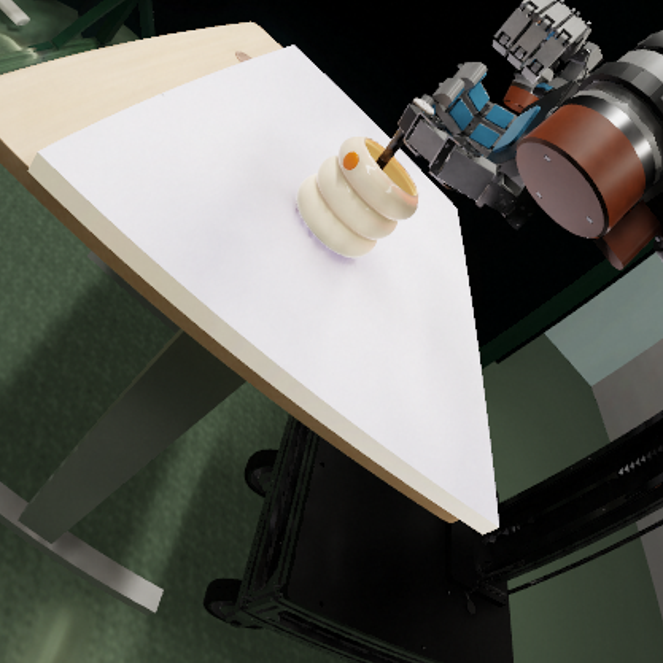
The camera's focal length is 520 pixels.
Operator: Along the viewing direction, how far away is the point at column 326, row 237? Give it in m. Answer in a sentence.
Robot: By my estimate, the point at column 326, row 237 is 0.518 meters from the camera.
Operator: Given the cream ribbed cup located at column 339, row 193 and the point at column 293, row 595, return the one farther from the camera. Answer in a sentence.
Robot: As for the cream ribbed cup located at column 339, row 193 and the point at column 293, row 595, the farther away is the point at column 293, row 595.
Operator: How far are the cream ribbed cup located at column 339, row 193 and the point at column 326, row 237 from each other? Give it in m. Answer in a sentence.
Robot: The point at column 326, row 237 lies at a distance from the cream ribbed cup located at column 339, row 193 of about 0.048 meters.
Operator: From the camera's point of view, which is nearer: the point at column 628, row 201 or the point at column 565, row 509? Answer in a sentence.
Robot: Of the point at column 628, row 201 and the point at column 565, row 509, the shallower in depth is the point at column 628, row 201.
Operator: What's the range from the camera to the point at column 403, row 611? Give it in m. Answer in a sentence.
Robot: The z-distance from the camera to the point at column 403, row 611 is 0.774 meters.
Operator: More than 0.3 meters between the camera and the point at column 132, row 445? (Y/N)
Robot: Y
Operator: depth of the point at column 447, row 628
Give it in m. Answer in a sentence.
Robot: In camera coordinates, the point at column 447, row 628 has a depth of 0.813 meters.
